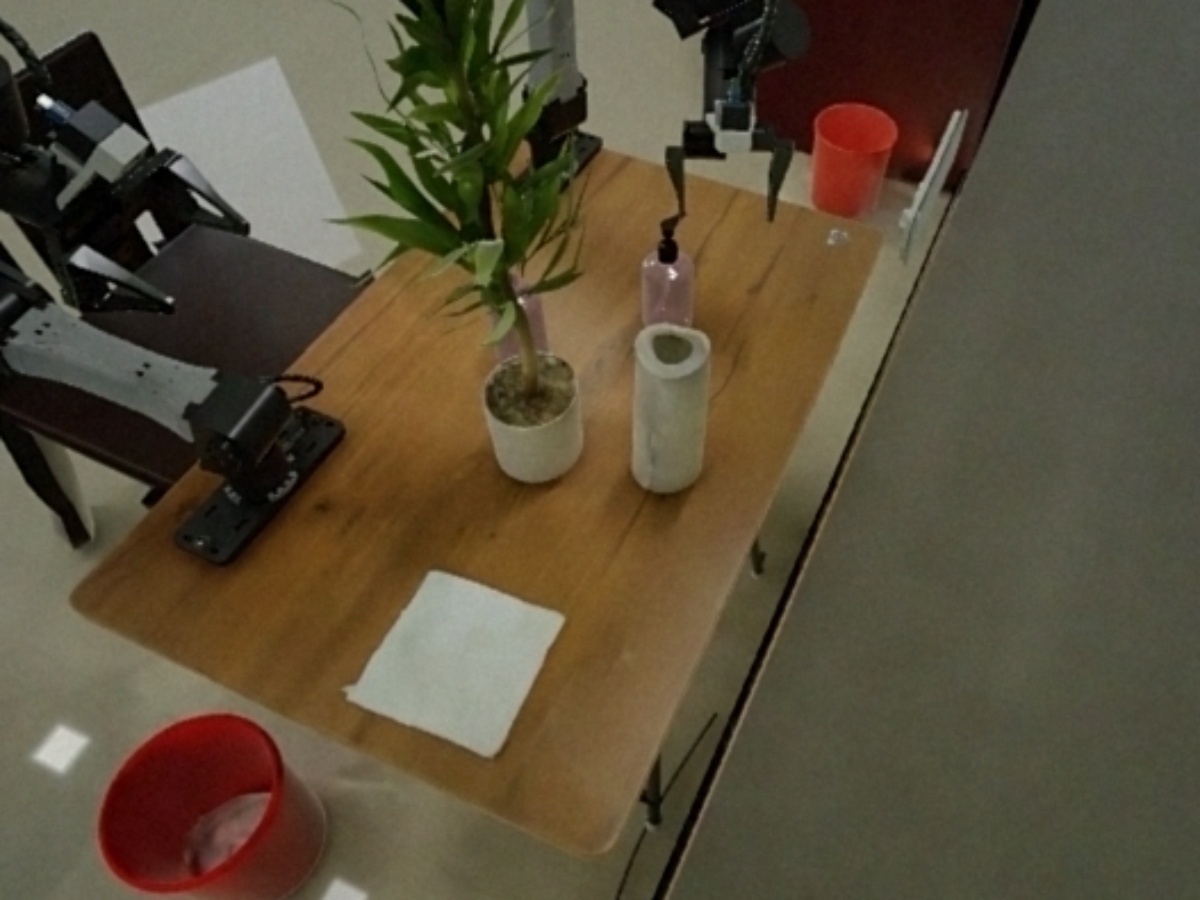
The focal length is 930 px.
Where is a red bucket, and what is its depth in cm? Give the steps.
Position in the image: (861, 165)
Edges: (815, 149), (885, 171)
Size in pixels = √((885 − 815)² + (171 − 149)²) = 73 px
Physical size ≈ 18.3 cm
Depth = focal length × physical size ÷ size in pixels = 930 × 18.3 ÷ 73 = 233.1 cm
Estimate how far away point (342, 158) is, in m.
2.506
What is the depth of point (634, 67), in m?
2.835
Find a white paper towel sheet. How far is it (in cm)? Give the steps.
Position in the image: (445, 668)
Edges: (416, 728), (487, 588)
Size in pixels = √((487 − 416)² + (728 − 588)²) = 157 px
Physical size ≈ 14.7 cm
Depth = focal length × physical size ÷ size in pixels = 930 × 14.7 ÷ 157 = 87.1 cm
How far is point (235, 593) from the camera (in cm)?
93.8
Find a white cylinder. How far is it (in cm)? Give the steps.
Position in the image: (663, 395)
Edges: (633, 406), (707, 409)
Size in pixels = √((707 − 633)² + (409 − 406)²) = 74 px
Physical size ≈ 7.6 cm
Depth = focal length × physical size ÷ size in pixels = 930 × 7.6 ÷ 74 = 95.5 cm
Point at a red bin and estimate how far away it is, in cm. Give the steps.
Position in the image: (217, 762)
Edges: (107, 788), (325, 828)
Size in pixels = √((325 − 107)² + (828 − 788)²) = 222 px
Physical size ≈ 31.7 cm
Depth = focal length × physical size ÷ size in pixels = 930 × 31.7 ÷ 222 = 132.8 cm
